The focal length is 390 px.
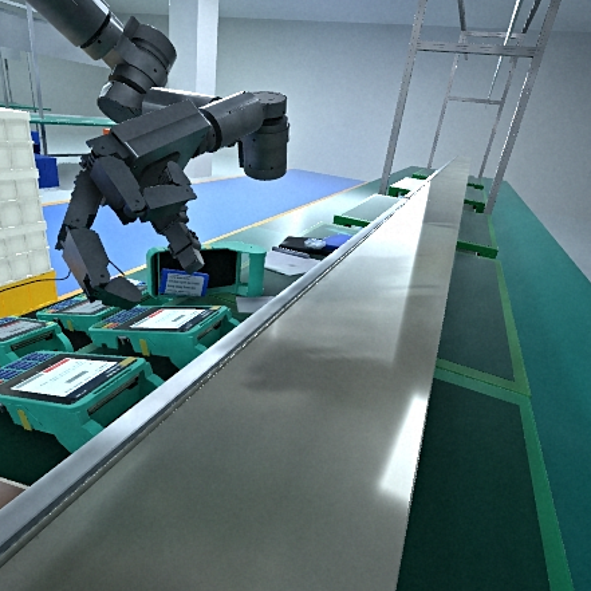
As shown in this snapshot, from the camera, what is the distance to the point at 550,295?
3.744 feet

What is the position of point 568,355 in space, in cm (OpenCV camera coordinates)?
(55.8, 12.2, 81.6)

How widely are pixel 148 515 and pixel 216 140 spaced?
0.398 m

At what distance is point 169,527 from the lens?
178 mm

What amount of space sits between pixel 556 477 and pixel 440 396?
216 mm

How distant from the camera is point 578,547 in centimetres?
42.3

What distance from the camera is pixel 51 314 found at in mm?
628

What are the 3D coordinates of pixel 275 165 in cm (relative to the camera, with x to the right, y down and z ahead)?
(-3.0, -19.0, 57.2)

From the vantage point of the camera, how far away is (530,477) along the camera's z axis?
1.158 feet

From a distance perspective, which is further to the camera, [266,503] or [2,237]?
[2,237]

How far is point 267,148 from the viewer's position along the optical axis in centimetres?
54.8

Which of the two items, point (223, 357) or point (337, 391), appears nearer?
point (337, 391)

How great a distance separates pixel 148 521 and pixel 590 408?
2.407 ft

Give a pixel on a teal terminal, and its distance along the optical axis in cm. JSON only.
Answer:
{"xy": [73, 405], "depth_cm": 27.9}

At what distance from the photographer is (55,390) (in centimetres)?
30.4

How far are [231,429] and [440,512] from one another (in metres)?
0.188

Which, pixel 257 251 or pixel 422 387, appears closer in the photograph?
pixel 422 387

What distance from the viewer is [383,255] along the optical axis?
60.2 cm
